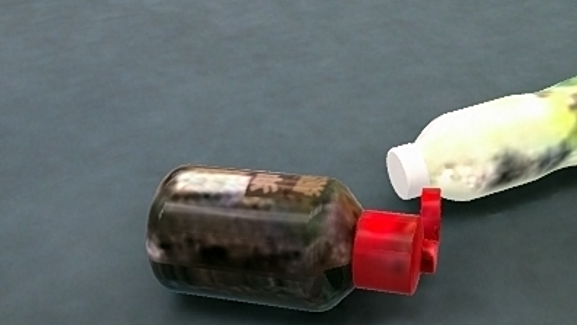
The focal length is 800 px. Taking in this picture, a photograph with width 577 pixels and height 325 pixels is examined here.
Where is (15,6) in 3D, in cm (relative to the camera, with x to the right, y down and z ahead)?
(-19.5, -11.1, 57.2)

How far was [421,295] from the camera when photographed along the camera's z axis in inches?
12.15

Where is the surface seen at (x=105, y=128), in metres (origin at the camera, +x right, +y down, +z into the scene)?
(-0.097, -0.018, 0.428)

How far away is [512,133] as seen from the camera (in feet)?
1.088

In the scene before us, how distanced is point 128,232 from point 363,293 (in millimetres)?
111

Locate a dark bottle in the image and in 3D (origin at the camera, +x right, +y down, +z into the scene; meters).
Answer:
(322, 263), at (0.012, 0.035, 0.277)

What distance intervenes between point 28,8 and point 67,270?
0.290 metres

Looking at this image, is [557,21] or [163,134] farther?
[557,21]

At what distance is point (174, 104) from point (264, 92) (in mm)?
50

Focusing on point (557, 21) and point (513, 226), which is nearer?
point (513, 226)

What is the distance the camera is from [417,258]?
282mm

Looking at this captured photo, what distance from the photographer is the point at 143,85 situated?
462mm

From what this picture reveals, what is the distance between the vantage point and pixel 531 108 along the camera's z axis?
0.338m

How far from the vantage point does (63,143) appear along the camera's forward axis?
1.378 feet

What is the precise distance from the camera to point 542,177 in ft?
1.181

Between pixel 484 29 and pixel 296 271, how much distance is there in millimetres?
255

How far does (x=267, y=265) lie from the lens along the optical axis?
28.1 centimetres

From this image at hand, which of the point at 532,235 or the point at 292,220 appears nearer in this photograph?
the point at 292,220
